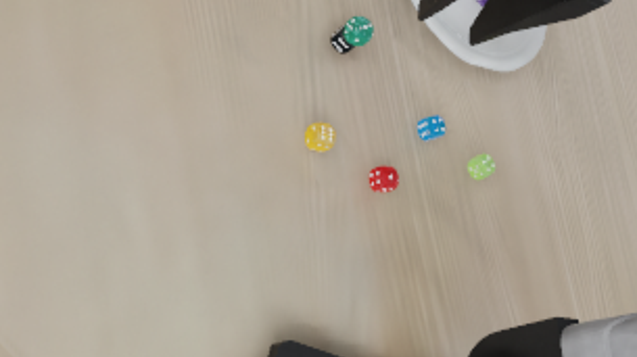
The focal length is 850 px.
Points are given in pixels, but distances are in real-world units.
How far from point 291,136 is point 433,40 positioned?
157 millimetres

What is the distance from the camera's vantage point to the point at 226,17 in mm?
508

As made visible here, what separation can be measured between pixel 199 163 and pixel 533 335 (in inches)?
7.88

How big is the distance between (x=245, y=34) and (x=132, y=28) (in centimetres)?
7.4

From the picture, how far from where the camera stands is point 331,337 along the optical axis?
19.39 inches

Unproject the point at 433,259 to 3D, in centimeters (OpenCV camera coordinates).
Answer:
(7.5, 5.3, 55.5)

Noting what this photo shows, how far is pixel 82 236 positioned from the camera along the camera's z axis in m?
0.421

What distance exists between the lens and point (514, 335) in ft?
1.296

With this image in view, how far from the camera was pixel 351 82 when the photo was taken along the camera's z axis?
0.554m

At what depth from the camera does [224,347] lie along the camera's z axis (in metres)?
0.451

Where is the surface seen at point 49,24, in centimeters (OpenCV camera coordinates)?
(-14.0, -8.0, 44.0)

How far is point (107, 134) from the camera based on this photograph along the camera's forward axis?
44.3 centimetres

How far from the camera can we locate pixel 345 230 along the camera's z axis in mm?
519

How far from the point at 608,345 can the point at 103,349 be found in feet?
0.764

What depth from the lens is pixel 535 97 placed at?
663 mm

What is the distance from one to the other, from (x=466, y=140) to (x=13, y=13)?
31.8cm

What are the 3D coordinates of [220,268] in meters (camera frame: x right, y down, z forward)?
(-0.053, 0.049, 0.462)
